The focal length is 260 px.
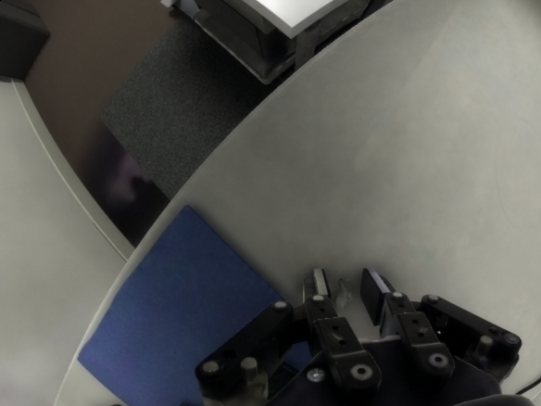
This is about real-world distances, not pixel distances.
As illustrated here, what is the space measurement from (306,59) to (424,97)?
0.421m

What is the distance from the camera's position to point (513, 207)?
5.40 inches

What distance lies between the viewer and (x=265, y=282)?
0.523ft

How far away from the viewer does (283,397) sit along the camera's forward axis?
60mm

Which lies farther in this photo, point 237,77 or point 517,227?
point 237,77

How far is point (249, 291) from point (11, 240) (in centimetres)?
104.4

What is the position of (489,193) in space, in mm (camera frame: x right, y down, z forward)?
(159, -11, 139)

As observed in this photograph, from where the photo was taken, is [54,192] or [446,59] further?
[54,192]

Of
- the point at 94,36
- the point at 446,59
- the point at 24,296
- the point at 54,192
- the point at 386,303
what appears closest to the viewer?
the point at 386,303

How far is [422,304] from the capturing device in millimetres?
103

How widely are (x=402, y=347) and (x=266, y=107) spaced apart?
0.142 meters

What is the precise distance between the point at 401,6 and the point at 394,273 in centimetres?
19.0

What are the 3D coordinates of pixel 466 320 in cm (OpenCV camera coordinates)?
(8.6, 5.1, 8.1)

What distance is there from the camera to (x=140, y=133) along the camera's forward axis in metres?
1.077

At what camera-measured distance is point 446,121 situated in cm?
13.6

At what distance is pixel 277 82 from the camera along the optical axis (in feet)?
3.055

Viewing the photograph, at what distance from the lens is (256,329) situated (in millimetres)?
94

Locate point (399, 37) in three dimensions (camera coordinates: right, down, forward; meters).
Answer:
(0.081, -0.112, 0.131)

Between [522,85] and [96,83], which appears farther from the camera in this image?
[96,83]

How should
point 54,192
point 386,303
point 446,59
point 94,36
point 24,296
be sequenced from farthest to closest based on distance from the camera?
point 94,36 > point 54,192 > point 24,296 > point 446,59 > point 386,303

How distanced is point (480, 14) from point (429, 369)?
0.245 m

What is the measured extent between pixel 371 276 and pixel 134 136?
1.232 metres

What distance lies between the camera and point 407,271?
6.05 inches
